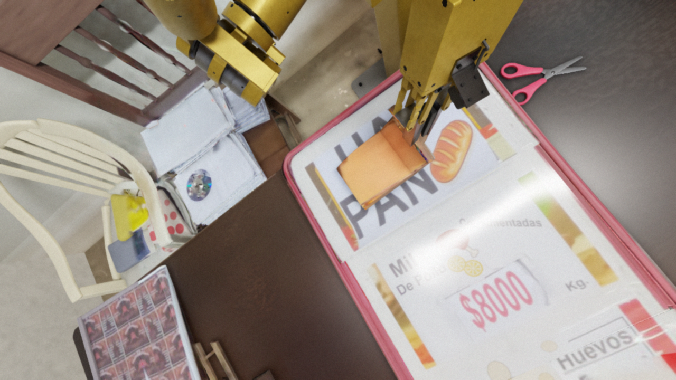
I want to know how far the orange rectangular slab at (381,176) is from the cream plastic armchair at (53,132). [centimeters] No need to be exact. Answer in a sentence.
Measured in 3D, the distance from the orange rectangular slab at (381,176) to the cream plastic armchair at (53,132) is 105 cm.
Which one is closer up, the cream plastic armchair at (53,132) or the spot at pixel (351,130)? Answer in a sentence.
Comparing how far the cream plastic armchair at (53,132) and the spot at pixel (351,130) are from the camera, the nearer is the spot at pixel (351,130).
depth of the spot at pixel (188,191)
[centimeters] No need to be exact. Answer in a sentence.
In this image, the depth of the spot at pixel (188,191) is roughly 98 cm.
Camera distance of the pink handled scissors at (526,70), in centimeters? No need to be exact. Answer in a sentence.
From the lens, the pink handled scissors at (526,70) is about 48 cm away.
How far back from the lens is the wooden stand at (234,377), in centimeters? No need to be exact. Answer in a sentence.
The wooden stand at (234,377) appears at a camera distance of 59 cm.
